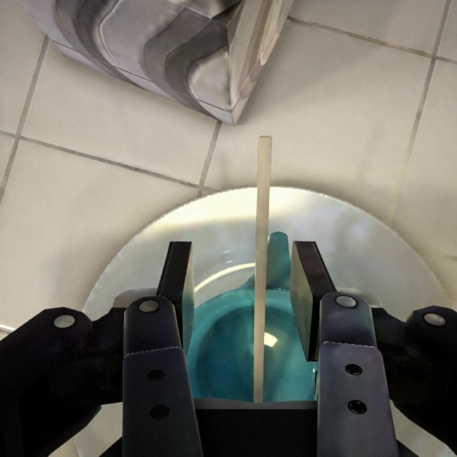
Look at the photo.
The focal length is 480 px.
Along the viewing direction, how far away is the thin beige stick at (258, 376)?

234 mm

Forward gap along the tool axis between gripper tips and the spot at pixel (281, 248)?

43 mm

Estimate how much forward motion is left before the fingertips draw even with the spot at pixel (350, 253).

92 mm

How far to go forward till I'm level with the spot at pixel (135, 82)?

139 mm

Determine the left-right offset of the spot at pixel (281, 248) from the fingertips.

right by 18 mm

What up/down adjustment of the end effector, in its own frame, centers it on the thin beige stick at (258, 376)?

down by 83 mm

For alignment with the spot at pixel (135, 82), how should the TCP move across and up or down in its own frame?

left by 58 mm, up by 44 mm

How far to the side of the end effector does the thin beige stick at (258, 376) lie?

right by 10 mm

